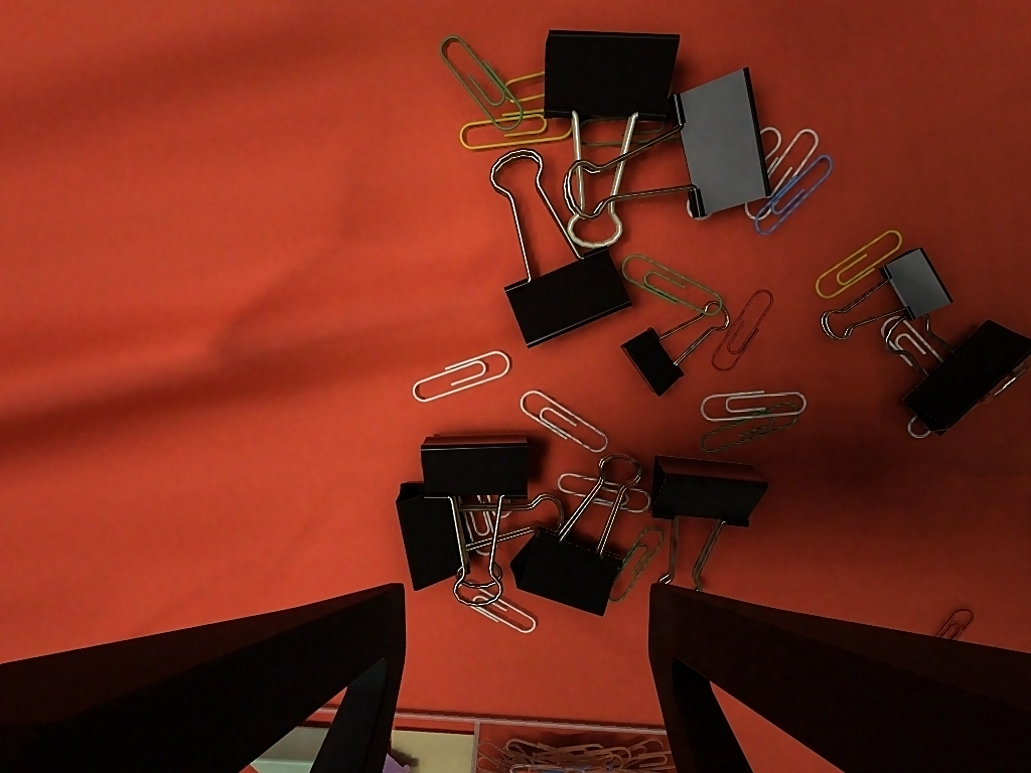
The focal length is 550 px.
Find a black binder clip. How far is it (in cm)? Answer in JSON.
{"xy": [506, 460], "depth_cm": 16.1}
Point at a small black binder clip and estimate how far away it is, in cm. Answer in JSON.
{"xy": [647, 359], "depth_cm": 16.2}
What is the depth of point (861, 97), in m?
0.15
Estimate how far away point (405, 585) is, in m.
0.19
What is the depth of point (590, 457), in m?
0.18
